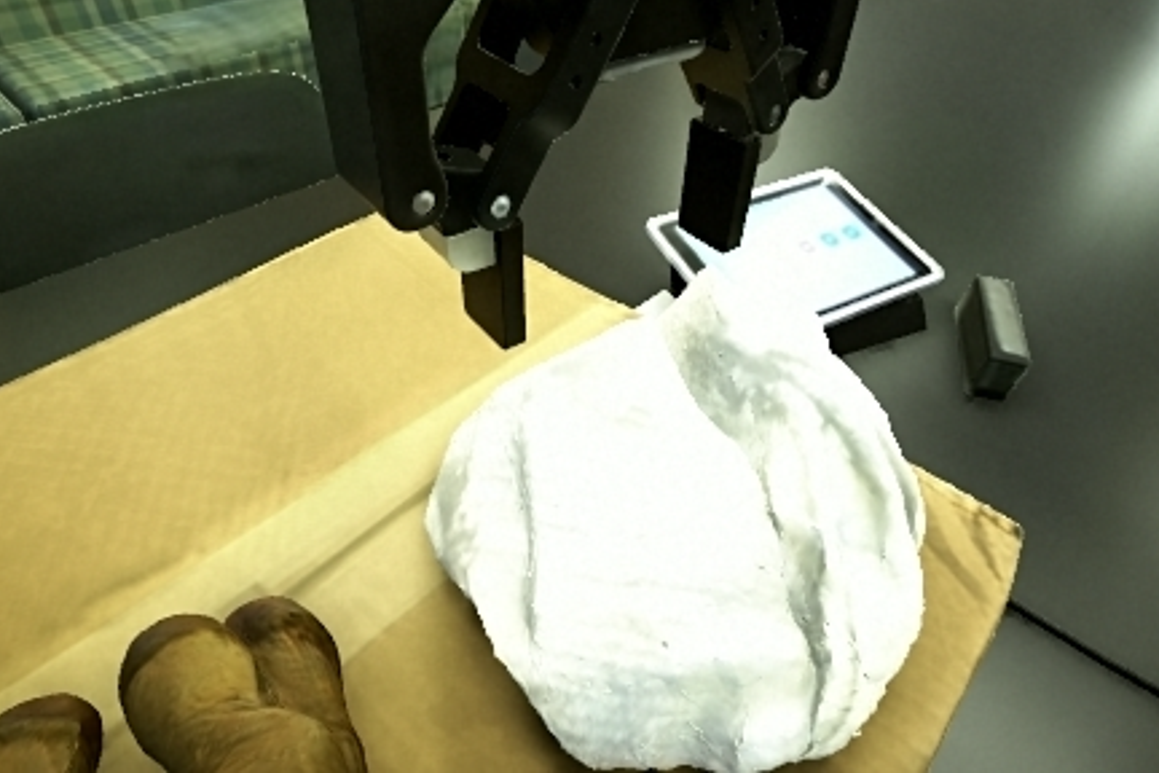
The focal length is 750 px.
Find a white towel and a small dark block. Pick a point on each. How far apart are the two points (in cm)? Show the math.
White towel: pixel (604, 527), depth ≈ 22.6 cm
Small dark block: pixel (983, 355), depth ≈ 70.7 cm
Gap across the image ≈ 38.9 cm
Depth gap = 70.7 − 22.6 = 48.1 cm
Straight-line distance = √(gap across the image² + depth gap²) = √(38.9² + 48.1²) = 61.9 cm
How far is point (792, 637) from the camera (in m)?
0.215
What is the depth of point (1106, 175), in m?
1.074
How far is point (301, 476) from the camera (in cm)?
28.7
